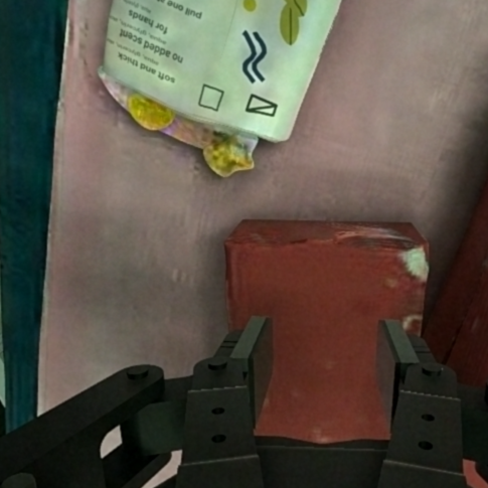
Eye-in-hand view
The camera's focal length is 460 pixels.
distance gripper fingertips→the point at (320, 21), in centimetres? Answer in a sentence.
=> The Euclidean distance from the gripper fingertips to the point at (320, 21) is 16.8 centimetres.
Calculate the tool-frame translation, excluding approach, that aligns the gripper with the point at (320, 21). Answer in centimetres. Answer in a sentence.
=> The sideways and vertical offset from the gripper's axis to the point at (320, 21) is 0.4 centimetres to the left and 12.5 centimetres up.
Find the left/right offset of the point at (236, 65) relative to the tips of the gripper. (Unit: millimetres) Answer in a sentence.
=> To line the gripper up with the point at (236, 65), it needs to move 46 millimetres to the left.
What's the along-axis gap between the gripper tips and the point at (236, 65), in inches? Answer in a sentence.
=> The point at (236, 65) lies ahead of the gripper tips, along the gripper axis, by 4.3 inches.
